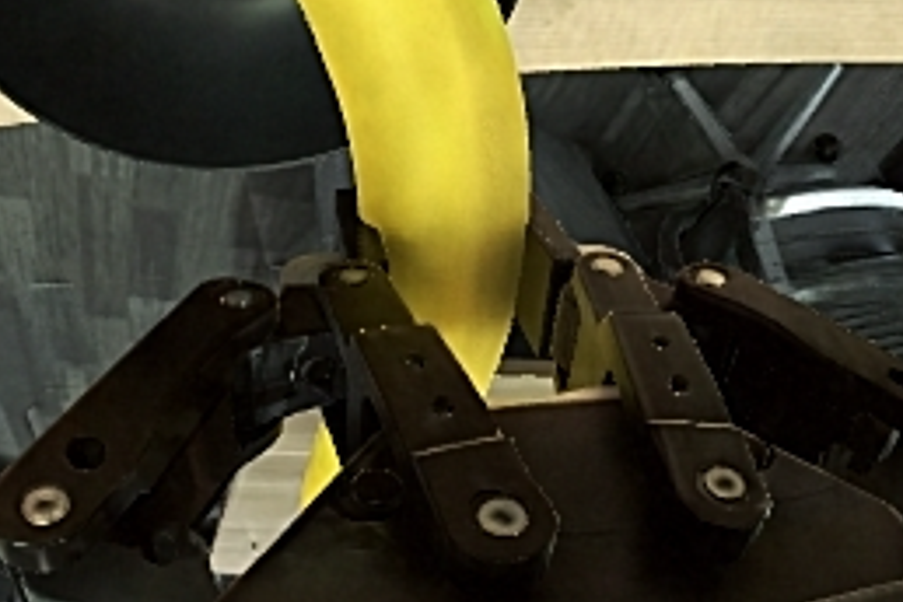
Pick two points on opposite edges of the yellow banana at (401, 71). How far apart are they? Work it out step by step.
Actual size ≈ 3.4 cm
Edges: (339, 104), (503, 18)
Size in the image = sqrt((503 - 339)^2 + (104 - 18)^2) = 185 px
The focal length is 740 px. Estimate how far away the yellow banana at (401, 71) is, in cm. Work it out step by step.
Depth = focal length * actual size / size in the image = 740 * 3.4 / 185 = 13.6 cm
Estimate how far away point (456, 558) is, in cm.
6.4
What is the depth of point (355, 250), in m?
0.13
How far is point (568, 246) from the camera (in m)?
0.14
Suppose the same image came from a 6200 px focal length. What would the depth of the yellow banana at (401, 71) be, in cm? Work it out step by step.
Depth = focal length * actual size / size in the image = 6200 * 3.4 / 185 = 113.9 cm
